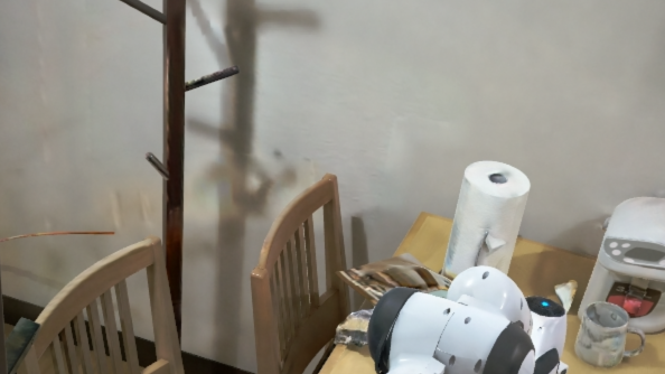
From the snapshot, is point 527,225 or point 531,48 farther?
point 527,225

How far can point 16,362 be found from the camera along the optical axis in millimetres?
1916

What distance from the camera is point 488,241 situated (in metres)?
2.757

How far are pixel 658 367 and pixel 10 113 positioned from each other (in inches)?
72.44

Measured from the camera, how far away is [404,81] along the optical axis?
9.907ft

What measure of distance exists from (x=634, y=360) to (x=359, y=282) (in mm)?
599

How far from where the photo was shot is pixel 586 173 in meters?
2.959

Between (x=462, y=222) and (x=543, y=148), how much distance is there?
32.6cm

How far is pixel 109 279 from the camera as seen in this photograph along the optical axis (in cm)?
271.3

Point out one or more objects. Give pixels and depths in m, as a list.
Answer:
- paper towel roll [492, 207]: 2.717 m
- coat stand [175, 56]: 2.859 m
- white kitchen appliance [634, 277]: 2.737 m
- chair [275, 297]: 2.878 m
- grey marbled mug [606, 337]: 2.650 m

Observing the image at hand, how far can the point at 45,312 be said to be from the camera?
2.538 m

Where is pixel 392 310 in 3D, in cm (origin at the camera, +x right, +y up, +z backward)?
(7.5, -15.6, -162.9)

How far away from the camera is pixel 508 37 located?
2873 millimetres

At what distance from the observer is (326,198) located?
3.072 m

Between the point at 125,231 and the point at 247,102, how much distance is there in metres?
0.598

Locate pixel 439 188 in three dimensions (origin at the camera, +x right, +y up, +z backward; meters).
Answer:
(0.257, -0.004, -3.123)

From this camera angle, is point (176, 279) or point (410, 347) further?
point (176, 279)
